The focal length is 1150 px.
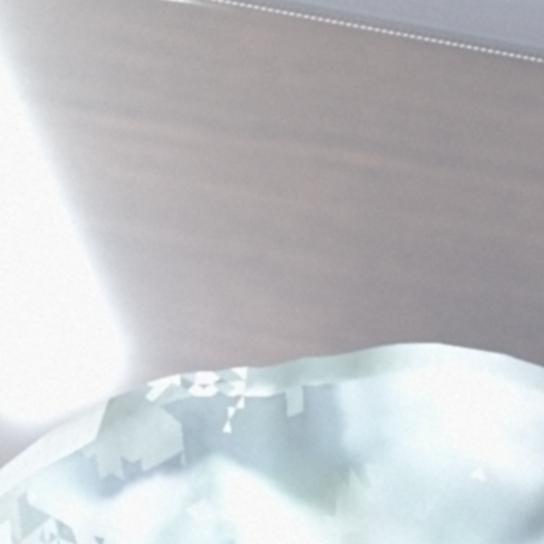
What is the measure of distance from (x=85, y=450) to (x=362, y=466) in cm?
2.1

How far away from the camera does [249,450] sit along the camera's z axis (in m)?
0.086

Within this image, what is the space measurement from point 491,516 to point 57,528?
0.106 ft

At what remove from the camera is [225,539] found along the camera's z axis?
0.088 meters

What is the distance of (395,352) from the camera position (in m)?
0.090

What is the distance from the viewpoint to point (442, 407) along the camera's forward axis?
0.086 m

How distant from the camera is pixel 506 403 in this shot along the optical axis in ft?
0.281

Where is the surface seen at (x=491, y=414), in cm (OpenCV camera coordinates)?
(1.6, 1.1, 8.5)

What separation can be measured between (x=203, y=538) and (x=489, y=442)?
0.90 inches

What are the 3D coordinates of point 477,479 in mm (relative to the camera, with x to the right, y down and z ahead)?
(15, 15, 83)

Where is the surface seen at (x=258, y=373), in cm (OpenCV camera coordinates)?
(-0.1, 0.8, 8.8)

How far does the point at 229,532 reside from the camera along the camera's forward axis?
8.8cm

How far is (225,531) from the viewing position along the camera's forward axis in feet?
0.288

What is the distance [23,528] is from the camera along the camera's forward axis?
0.087 meters

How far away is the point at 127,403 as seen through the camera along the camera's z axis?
0.092 meters

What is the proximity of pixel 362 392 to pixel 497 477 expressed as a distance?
1.2cm
